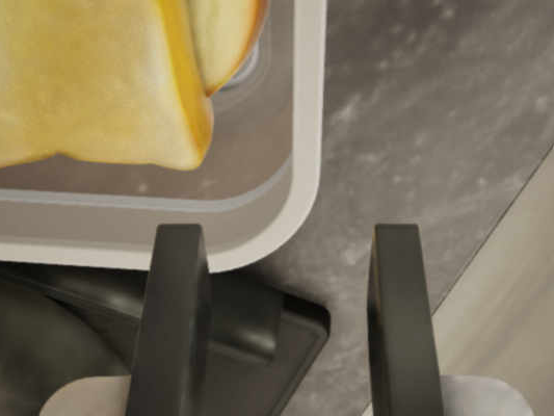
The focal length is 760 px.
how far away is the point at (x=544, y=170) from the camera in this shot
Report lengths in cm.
About 123 cm from the camera.
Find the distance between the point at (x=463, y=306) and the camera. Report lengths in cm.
142 cm or so.
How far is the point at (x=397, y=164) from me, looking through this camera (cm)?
I'd estimate 24 cm.
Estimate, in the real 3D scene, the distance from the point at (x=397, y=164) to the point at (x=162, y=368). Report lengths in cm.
roughly 16 cm
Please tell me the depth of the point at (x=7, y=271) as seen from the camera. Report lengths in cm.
24 cm from the camera.
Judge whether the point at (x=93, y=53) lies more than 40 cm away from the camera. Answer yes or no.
No
